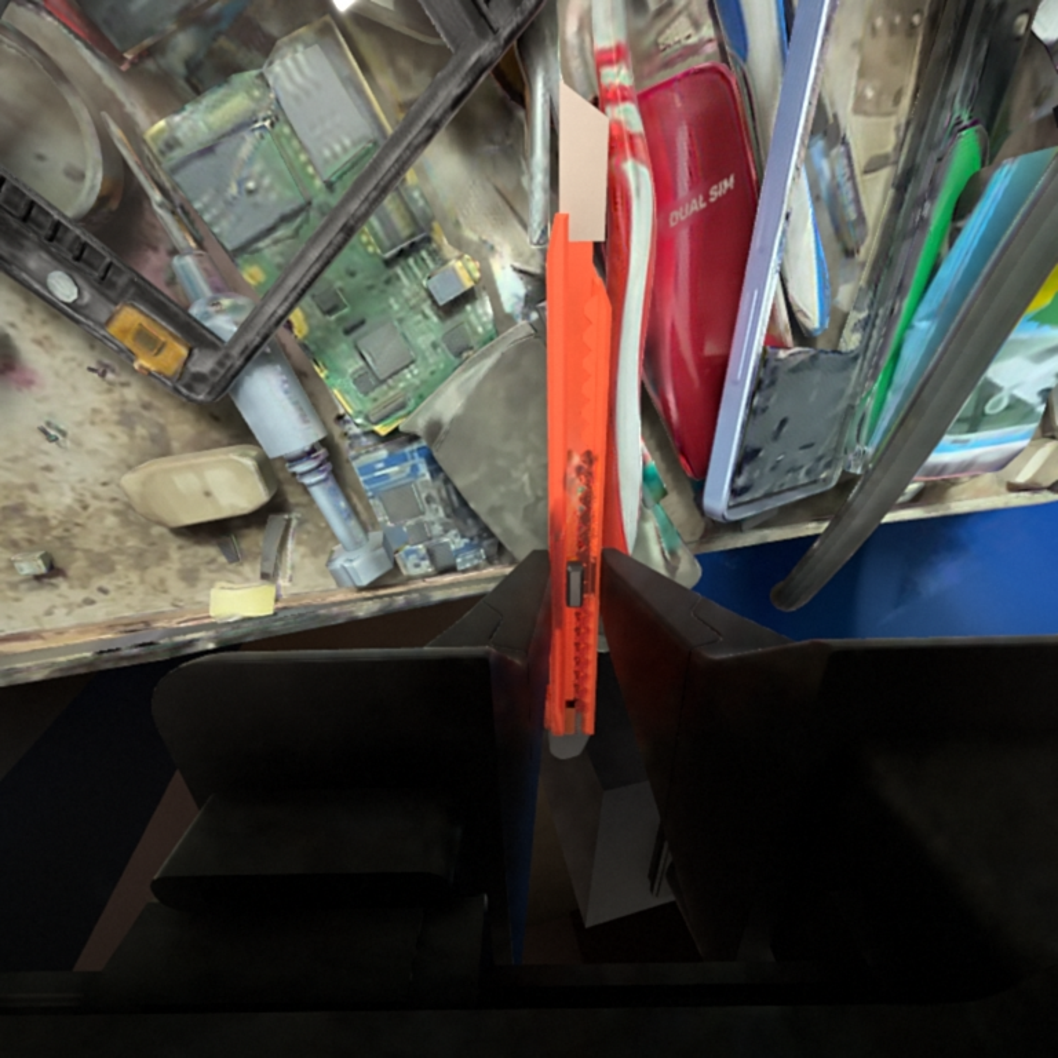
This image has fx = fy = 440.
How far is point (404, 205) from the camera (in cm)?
10.8
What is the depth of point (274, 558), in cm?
14.0
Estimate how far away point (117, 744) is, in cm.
33.0
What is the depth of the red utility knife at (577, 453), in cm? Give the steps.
True size ≈ 14.6 cm
Edge pixels: (577, 754), (579, 95)
Size in pixels = √((579 − 577)² + (754 − 95)²) = 659 px
Depth = focal length × true size / size in pixels = 440 × 14.6 / 659 = 9.7 cm
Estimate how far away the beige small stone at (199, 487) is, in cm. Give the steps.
True size ≈ 1.9 cm
Edge pixels: (193, 453), (206, 521)
Size in pixels = √((206 − 193)² + (521 − 453)²) = 69 px
Depth = focal length × true size / size in pixels = 440 × 1.9 / 69 = 12.1 cm
